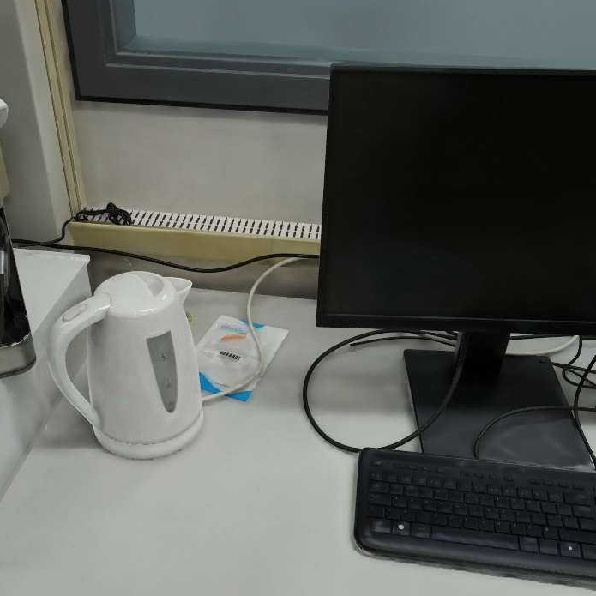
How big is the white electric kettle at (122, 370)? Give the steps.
Physical size ≈ 23.1 cm
Edge pixels: (115, 275), (129, 444)
Apparent size = √((129 - 115)² + (444 - 275)²) = 170 px
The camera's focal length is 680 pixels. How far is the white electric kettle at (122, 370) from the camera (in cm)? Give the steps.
Depth = focal length · physical size / apparent size = 680 · 23.1 / 170 = 92.4 cm
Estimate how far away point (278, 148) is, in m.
1.172
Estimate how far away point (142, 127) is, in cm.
118.5
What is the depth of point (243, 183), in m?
1.218
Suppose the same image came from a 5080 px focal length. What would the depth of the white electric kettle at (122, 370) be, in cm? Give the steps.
Depth = focal length · physical size / apparent size = 5080 · 23.1 / 170 = 690.3 cm
